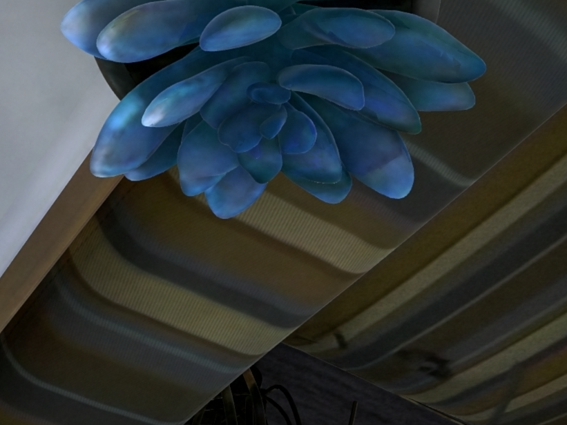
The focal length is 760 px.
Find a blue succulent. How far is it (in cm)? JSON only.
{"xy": [228, 12], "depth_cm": 10.2}
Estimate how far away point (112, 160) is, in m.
0.12
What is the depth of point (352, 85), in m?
0.11
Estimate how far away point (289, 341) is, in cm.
66.6
